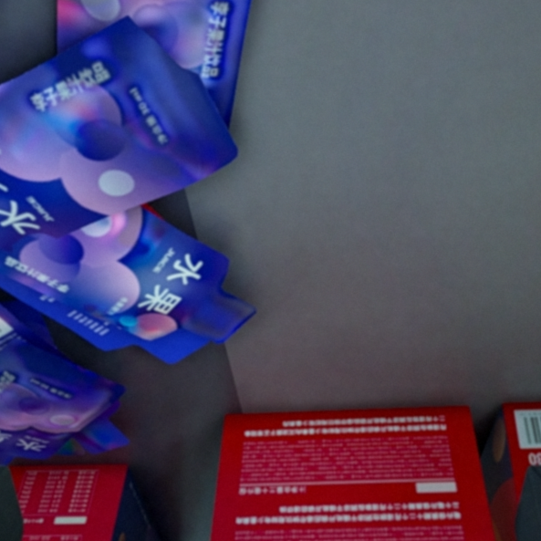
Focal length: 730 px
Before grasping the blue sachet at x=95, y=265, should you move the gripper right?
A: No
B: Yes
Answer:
A
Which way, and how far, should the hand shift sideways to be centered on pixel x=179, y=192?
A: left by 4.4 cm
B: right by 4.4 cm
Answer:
A
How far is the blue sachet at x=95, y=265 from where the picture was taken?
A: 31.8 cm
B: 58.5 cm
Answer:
A
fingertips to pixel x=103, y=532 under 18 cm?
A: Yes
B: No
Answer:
B
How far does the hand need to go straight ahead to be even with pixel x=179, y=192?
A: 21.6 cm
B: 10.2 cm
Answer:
A
